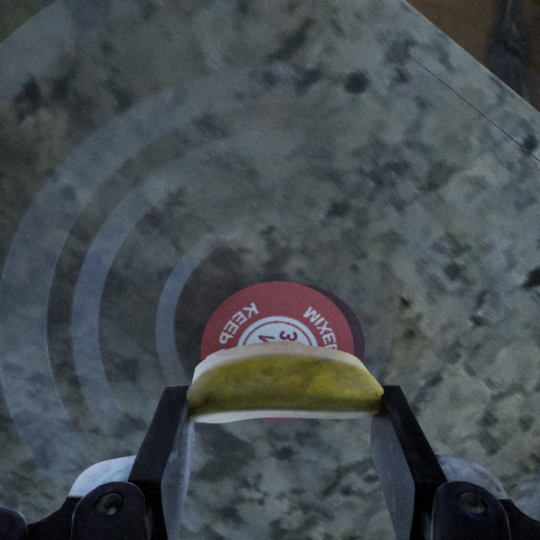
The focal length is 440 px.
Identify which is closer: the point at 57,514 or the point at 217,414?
the point at 57,514

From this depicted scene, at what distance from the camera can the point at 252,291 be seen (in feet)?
0.469

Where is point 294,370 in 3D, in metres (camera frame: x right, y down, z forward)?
(0.006, 0.026, 0.111)

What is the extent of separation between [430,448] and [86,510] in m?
0.069

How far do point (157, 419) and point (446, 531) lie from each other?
66 millimetres

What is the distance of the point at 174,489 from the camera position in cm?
9.6

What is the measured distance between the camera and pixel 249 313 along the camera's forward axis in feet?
0.476

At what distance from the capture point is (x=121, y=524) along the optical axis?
7.3 cm

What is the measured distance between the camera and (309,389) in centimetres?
10.8

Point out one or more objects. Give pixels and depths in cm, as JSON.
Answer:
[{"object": "yellow wedge", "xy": [233, 384], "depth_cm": 10.9}]

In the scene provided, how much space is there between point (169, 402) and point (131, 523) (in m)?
0.040

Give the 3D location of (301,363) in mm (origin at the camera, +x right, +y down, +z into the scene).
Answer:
(8, 24, 113)

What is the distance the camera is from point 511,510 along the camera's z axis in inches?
3.24

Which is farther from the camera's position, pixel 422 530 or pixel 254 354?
pixel 254 354

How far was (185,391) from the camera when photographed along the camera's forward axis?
0.116 metres

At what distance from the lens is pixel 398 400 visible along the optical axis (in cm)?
11.1

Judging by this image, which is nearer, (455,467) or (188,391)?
(455,467)

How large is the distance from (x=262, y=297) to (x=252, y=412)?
0.144ft
